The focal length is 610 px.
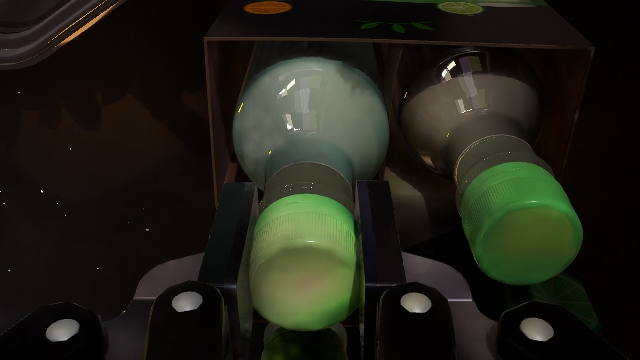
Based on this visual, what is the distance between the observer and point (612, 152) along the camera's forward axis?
0.32 m

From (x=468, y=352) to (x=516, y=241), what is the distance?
0.160 feet

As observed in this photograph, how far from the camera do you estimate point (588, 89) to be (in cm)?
30.0

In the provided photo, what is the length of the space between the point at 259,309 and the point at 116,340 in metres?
0.04

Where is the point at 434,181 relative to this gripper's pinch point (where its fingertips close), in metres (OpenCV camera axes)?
(0.043, -0.008, 0.066)

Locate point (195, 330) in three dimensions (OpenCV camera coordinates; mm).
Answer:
(-19, 23, 95)

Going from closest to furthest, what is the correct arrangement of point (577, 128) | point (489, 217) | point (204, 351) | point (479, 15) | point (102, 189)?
point (204, 351) → point (489, 217) → point (479, 15) → point (577, 128) → point (102, 189)

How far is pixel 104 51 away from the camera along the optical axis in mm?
294

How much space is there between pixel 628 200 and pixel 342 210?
257mm

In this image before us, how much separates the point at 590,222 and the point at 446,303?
0.900 ft

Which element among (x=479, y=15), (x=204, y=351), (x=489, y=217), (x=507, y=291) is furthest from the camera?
(x=479, y=15)

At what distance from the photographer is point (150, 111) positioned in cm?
31.0

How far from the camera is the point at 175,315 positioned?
0.321 feet

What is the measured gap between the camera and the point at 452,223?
19.2 cm

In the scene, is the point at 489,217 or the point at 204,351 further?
the point at 489,217

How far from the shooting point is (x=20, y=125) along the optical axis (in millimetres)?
316

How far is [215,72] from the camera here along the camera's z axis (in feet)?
0.62

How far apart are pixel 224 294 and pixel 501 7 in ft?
0.48

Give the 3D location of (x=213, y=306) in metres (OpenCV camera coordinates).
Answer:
(-0.017, 0.021, 0.100)

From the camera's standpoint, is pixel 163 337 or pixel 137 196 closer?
pixel 163 337

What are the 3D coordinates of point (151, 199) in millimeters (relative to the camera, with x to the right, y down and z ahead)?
(-93, 11, 339)

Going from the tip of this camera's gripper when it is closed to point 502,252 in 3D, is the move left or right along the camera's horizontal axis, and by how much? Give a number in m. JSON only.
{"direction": "right", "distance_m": 0.046}

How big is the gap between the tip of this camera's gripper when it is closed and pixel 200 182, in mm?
196

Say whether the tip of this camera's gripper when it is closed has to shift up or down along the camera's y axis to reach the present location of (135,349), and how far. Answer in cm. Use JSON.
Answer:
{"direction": "down", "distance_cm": 1.9}

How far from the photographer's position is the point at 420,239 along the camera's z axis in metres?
0.18

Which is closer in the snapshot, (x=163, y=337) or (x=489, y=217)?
(x=163, y=337)

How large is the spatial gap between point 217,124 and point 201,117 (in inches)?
4.71
